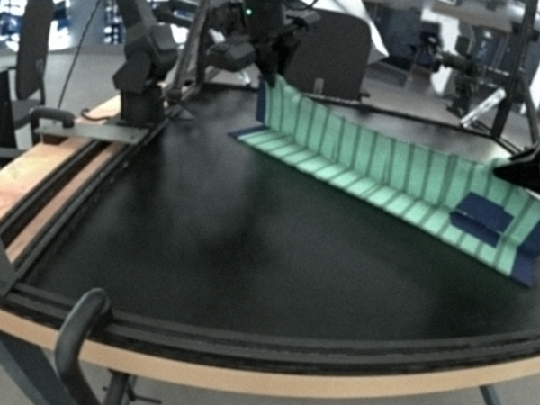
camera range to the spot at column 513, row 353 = 20.7 cm
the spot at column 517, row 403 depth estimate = 90.1 cm
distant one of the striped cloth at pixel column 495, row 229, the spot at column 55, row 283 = the striped cloth at pixel column 495, row 229
